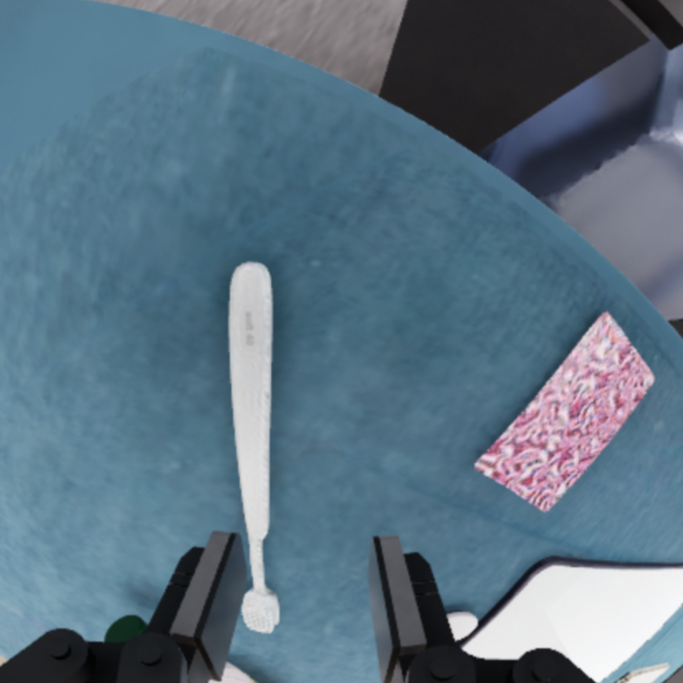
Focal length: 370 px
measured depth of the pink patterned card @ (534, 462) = 6in
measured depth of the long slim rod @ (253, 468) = 5in
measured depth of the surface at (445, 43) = 9in
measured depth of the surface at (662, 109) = 6in
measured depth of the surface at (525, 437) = 6in
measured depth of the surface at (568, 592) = 7in
